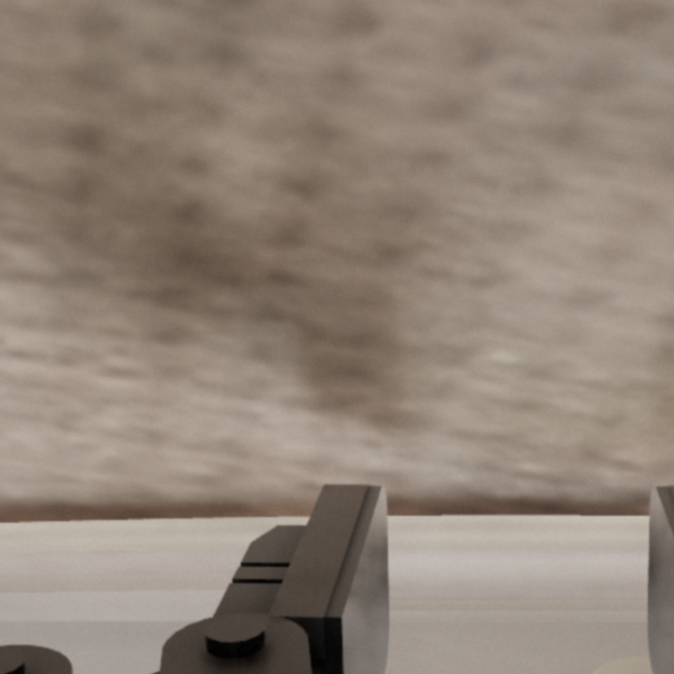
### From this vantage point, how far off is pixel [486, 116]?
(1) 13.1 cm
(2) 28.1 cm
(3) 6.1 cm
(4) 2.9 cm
(1) 13.1 cm

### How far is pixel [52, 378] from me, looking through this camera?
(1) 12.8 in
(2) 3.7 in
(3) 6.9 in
(3) 6.9 in

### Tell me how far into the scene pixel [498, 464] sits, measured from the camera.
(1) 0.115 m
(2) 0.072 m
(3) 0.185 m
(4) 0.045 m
(3) 0.185 m

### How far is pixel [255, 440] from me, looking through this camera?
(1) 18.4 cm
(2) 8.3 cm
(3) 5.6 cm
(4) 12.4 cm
(1) 18.4 cm

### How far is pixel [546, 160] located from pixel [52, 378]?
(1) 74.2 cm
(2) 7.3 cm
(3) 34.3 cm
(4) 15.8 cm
(2) 7.3 cm

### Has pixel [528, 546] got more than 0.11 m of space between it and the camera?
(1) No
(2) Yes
(2) Yes

